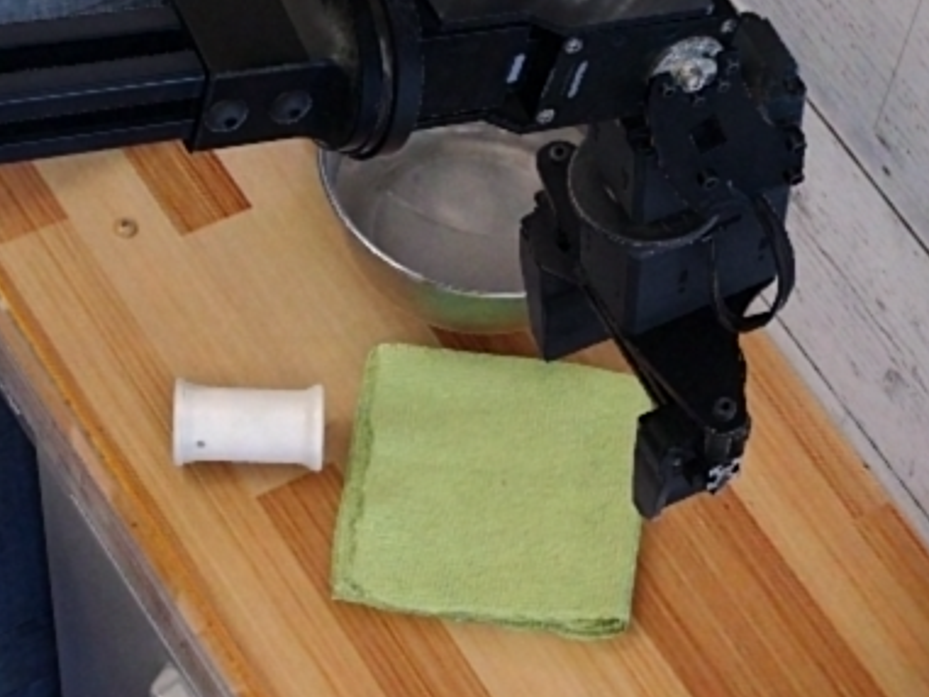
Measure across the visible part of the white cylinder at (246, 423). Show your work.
True span ≈ 5.1 cm
Edges: (173, 421), (323, 426)
Span in pixels = √((323 - 173)² + (426 - 421)²) = 150 px
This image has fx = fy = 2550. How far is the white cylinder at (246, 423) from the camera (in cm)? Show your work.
Depth = focal length × true span / span in pixels = 2550 × 5.1 / 150 = 86.7 cm
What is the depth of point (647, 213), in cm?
61.8
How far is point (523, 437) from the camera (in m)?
0.914
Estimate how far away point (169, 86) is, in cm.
50.4
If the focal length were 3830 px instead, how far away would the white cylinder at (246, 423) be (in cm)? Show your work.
Depth = focal length × true span / span in pixels = 3830 × 5.1 / 150 = 130.2 cm
